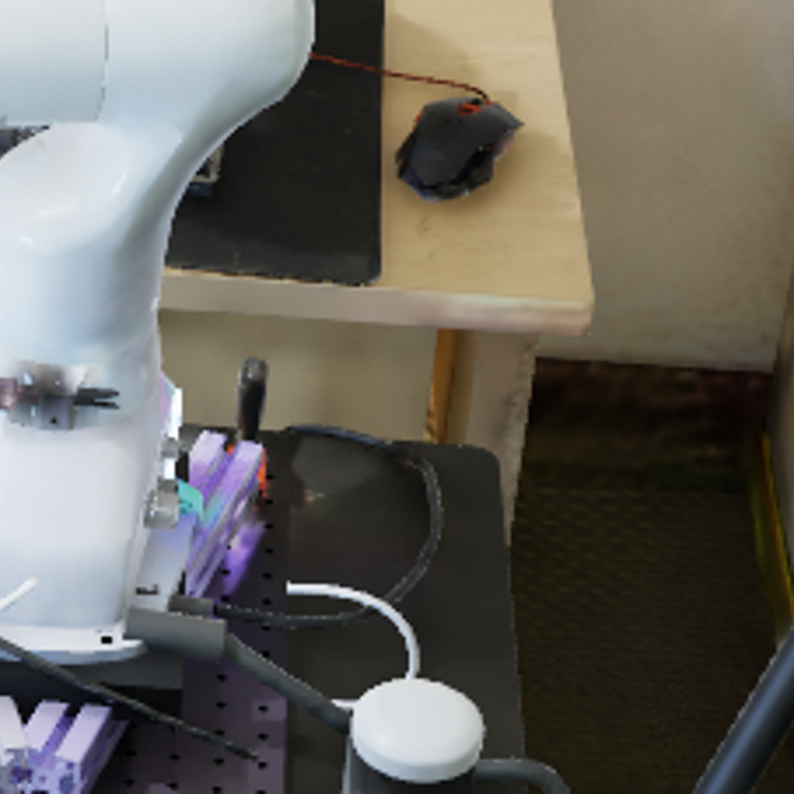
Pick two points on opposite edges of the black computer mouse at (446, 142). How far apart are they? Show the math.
Actual size ≈ 6.1 cm
Opposite edges: (416, 125), (492, 168)
Size in the image = sqrt((492 - 416)^2 + (168 - 125)^2) = 87 px
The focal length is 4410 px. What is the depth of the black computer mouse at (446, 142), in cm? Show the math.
Depth = focal length * actual size / size in the image = 4410 * 6.1 / 87 = 309.2 cm
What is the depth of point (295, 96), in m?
3.124
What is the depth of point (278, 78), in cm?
245.0
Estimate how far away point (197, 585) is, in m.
2.650
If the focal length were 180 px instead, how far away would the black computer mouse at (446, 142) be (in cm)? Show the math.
Depth = focal length * actual size / size in the image = 180 * 6.1 / 87 = 12.6 cm
